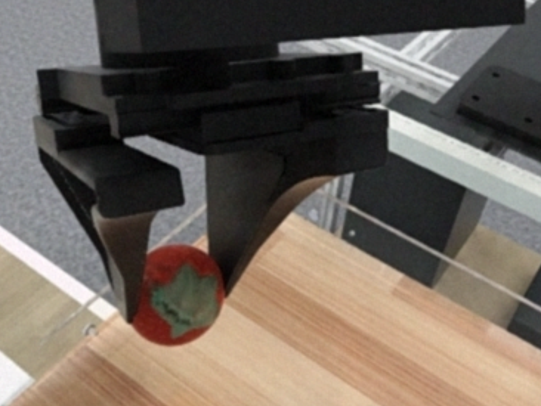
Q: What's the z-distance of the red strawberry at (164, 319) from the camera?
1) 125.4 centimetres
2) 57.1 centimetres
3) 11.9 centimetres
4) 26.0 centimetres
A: 4
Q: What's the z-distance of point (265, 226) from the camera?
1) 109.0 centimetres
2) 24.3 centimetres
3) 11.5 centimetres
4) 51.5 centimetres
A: 2
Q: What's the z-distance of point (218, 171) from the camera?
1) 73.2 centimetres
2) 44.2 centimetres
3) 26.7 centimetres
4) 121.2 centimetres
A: 3
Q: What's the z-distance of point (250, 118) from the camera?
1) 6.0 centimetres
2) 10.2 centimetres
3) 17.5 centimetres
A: 3
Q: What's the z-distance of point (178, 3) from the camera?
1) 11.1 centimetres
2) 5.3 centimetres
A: 1
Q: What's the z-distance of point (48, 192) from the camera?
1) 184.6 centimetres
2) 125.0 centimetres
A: 2
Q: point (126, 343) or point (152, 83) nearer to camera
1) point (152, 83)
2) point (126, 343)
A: 1
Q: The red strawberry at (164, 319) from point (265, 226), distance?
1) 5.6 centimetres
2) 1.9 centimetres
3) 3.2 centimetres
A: 1
